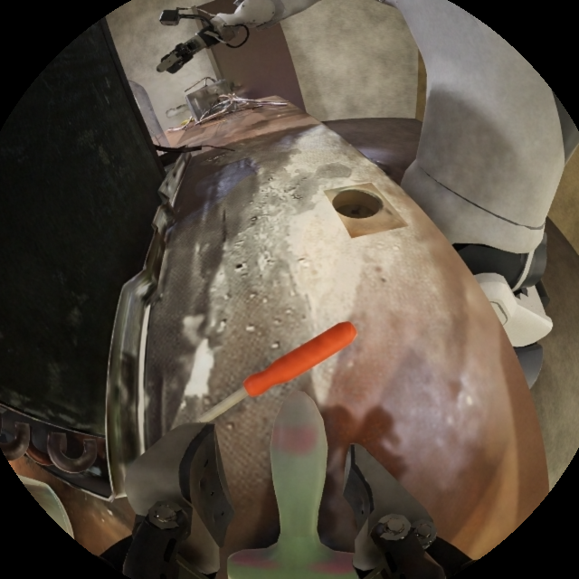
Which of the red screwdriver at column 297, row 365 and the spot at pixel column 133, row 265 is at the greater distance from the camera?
the spot at pixel column 133, row 265
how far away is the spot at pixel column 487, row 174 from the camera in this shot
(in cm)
around 15 cm
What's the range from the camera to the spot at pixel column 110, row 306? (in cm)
around 14 cm
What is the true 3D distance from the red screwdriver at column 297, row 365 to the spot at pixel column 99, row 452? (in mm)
around 178 mm
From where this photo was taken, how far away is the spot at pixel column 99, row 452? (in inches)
around 4 in
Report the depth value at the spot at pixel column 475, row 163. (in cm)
around 15 cm
